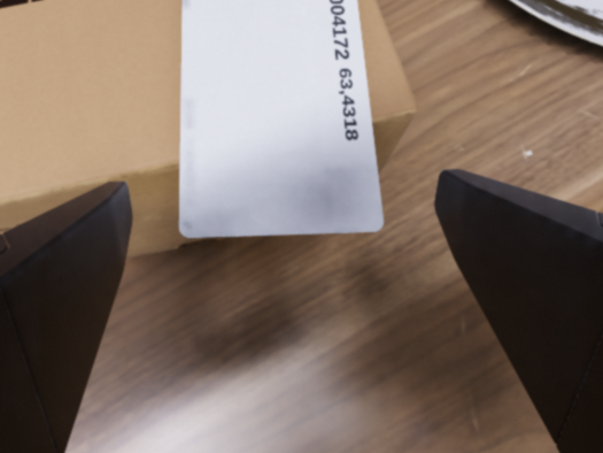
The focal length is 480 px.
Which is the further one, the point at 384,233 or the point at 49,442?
the point at 384,233

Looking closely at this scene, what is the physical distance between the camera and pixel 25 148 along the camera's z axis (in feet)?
0.408

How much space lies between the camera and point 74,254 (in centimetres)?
7.7

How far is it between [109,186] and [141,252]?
4.05 inches

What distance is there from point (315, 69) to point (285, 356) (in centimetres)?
12.1

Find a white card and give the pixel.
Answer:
(300,89)

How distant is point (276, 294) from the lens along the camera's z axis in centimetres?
21.0

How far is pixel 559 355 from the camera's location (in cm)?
8.2

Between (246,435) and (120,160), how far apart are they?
12.6 cm

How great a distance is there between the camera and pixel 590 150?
0.242 metres

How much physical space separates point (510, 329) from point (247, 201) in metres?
0.066

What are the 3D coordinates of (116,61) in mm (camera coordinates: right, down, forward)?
(-55, -49, 134)

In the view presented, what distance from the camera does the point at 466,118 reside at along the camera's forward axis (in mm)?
240

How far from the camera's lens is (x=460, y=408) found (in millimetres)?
206

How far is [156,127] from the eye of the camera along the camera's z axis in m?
0.130

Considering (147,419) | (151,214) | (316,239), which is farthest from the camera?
(316,239)

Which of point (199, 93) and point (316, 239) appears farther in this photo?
point (316, 239)

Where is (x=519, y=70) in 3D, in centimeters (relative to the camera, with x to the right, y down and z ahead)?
(10.9, -7.9, 25.0)
